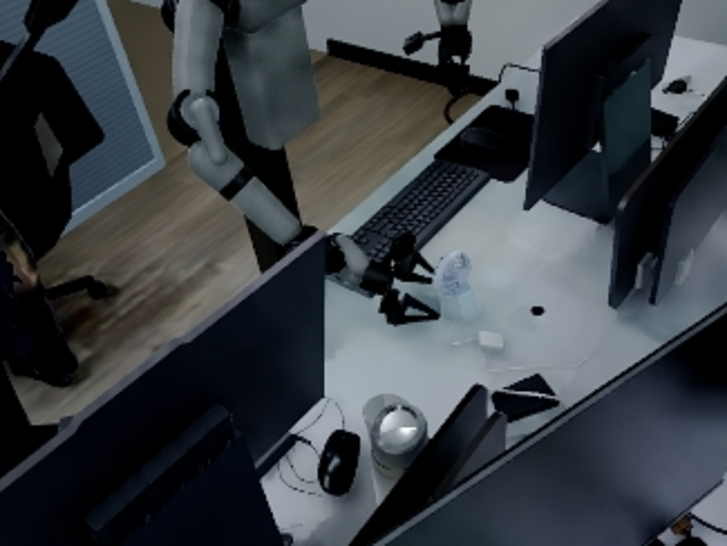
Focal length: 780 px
Depth estimate for the small blue fan @ x=459, y=292, please.
approx. 1.35 metres
What is the depth value of pixel x=289, y=233?
approx. 1.34 metres
Is pixel x=249, y=57 further back in the scene than the black computer monitor @ x=584, y=77? Yes or no?
yes
I need to know: is pixel x=600, y=54 over 3 metres from the camera? Yes or no?
no
Pixel x=14, y=446 or pixel x=220, y=251, farther from camera?
pixel x=220, y=251
Looking at this photo, would you say pixel x=280, y=265 is nearer to the camera than pixel x=620, y=137? Yes or no?
yes
What's the length of the vector from the black computer monitor @ x=584, y=77 to the small blue fan @ x=459, y=292?
approx. 0.43 metres
